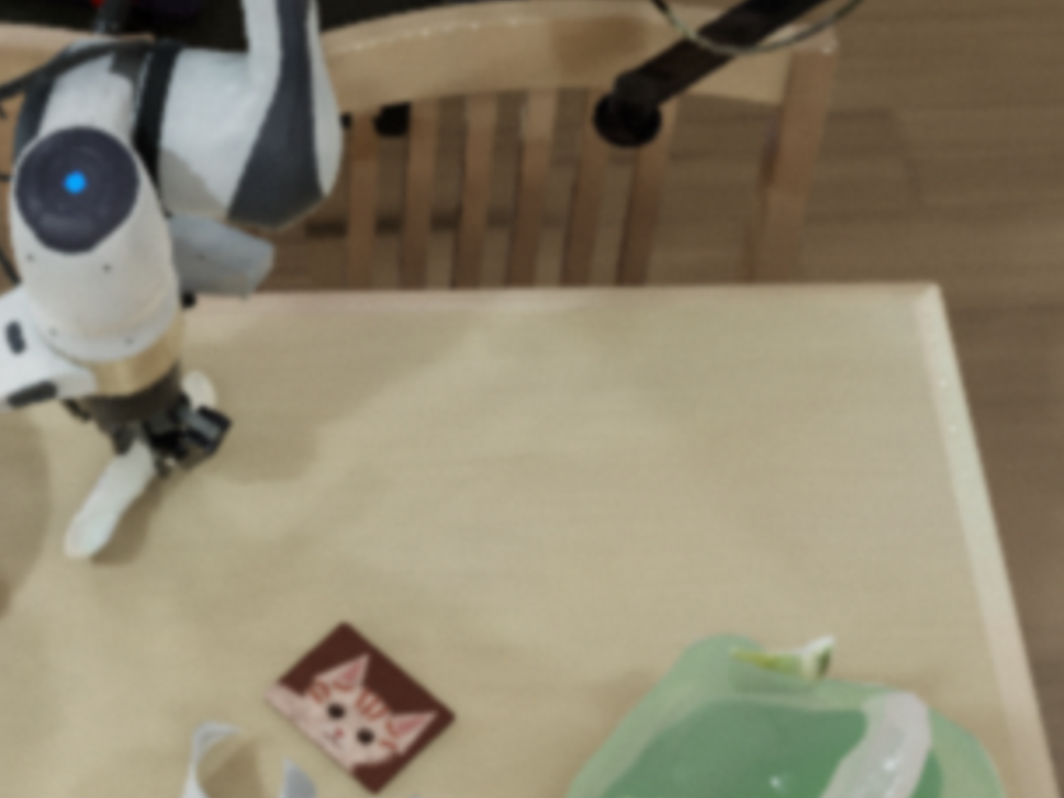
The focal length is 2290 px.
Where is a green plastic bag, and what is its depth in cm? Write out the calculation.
Position in the image: (680, 796)
Endpoints: (591, 759), (993, 765)
Size in the image = sqrt((993 - 591)^2 + (765 - 759)^2) = 402 px
Real size: about 23.5 cm
Depth = focal length * real size / size in the image = 2290 * 23.5 / 402 = 133.9 cm
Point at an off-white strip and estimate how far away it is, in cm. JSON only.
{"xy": [78, 537], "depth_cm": 150.8}
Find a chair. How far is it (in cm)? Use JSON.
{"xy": [523, 33], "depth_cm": 166.6}
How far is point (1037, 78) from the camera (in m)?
2.789
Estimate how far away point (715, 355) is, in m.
1.636
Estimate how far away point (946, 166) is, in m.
2.714
